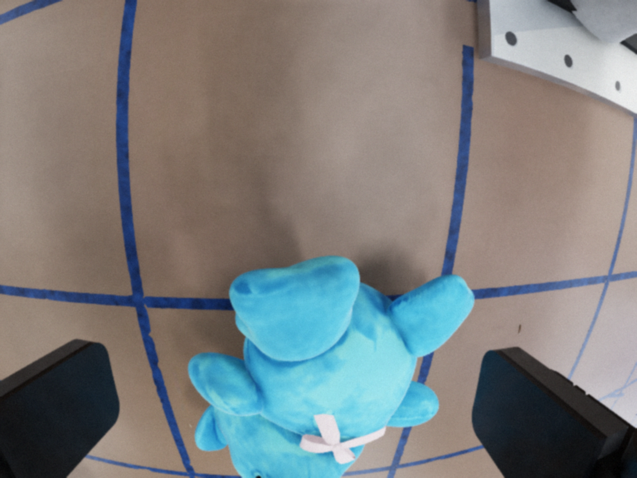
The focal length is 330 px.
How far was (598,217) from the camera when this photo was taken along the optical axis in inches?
9.92

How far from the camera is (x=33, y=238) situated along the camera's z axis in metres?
0.199

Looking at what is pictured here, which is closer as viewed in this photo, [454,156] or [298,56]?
[298,56]

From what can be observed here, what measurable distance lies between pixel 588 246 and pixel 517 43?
21.8 cm

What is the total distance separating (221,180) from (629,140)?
40.5 centimetres

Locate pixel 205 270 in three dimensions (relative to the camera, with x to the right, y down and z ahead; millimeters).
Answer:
(-81, 22, 224)

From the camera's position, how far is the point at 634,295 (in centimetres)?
30.1

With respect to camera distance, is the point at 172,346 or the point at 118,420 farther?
the point at 118,420

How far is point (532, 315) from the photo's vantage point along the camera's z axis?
0.901ft

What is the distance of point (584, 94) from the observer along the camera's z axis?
210mm

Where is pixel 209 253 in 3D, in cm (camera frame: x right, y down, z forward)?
(-7.6, 1.0, 22.1)

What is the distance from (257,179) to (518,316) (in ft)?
0.877

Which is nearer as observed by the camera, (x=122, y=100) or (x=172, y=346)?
(x=122, y=100)

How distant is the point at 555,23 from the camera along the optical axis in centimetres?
17.5

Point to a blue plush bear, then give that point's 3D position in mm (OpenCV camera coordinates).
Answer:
(303,376), at (-7, 67, 150)

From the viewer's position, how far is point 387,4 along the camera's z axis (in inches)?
7.12

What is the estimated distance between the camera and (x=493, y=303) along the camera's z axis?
0.860 feet

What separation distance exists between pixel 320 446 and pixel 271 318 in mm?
96
